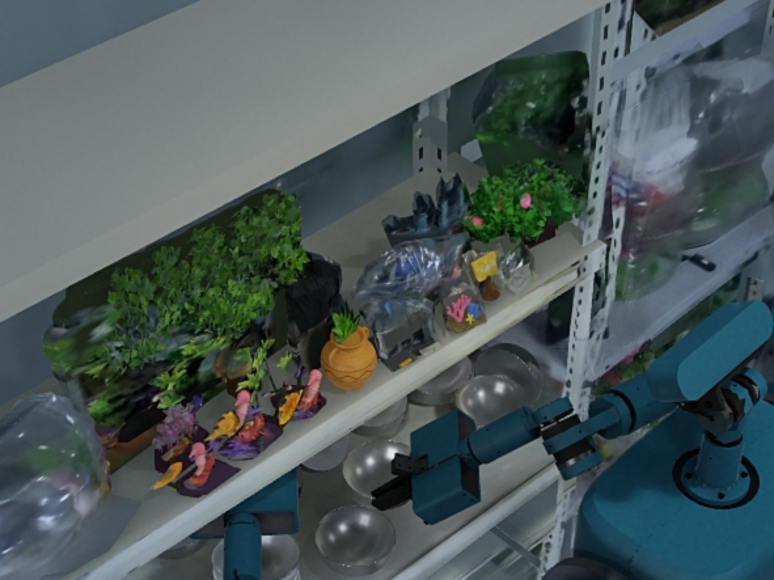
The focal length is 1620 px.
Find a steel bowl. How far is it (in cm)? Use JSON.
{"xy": [343, 538], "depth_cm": 235.5}
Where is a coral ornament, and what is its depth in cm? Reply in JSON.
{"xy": [252, 432], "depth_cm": 200.3}
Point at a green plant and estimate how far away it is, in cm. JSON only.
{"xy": [502, 200], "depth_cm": 221.0}
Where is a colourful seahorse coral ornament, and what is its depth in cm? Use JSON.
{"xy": [198, 479], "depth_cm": 194.2}
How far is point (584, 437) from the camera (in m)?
2.132
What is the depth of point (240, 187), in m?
1.715
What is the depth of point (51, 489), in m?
1.837
